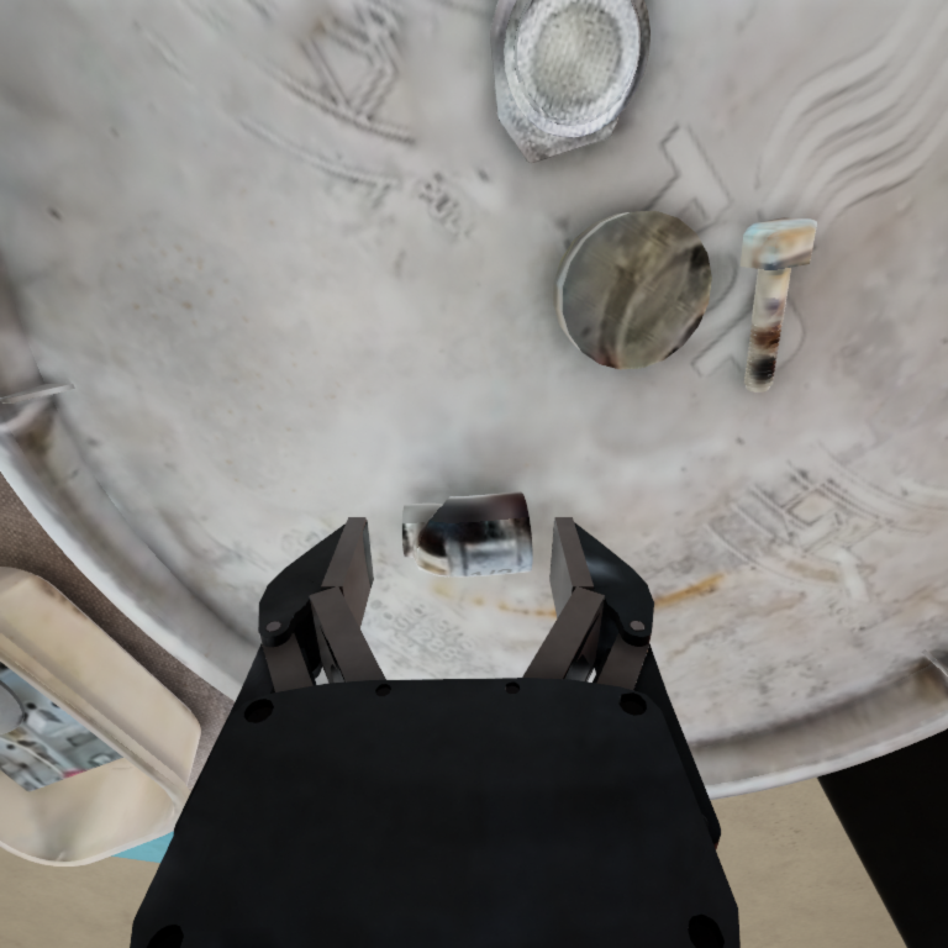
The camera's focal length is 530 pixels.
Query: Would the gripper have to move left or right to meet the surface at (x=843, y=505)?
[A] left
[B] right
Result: B
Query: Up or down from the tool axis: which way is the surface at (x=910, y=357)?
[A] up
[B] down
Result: A
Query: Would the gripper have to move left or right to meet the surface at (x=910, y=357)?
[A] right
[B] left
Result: A
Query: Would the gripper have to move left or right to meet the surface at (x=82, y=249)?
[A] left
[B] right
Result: A
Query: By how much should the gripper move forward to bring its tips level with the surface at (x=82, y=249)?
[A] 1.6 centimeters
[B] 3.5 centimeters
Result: A
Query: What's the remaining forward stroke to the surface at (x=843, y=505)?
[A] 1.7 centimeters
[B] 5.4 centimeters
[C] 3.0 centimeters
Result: A
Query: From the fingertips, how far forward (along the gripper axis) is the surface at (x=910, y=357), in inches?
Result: 0.7 inches
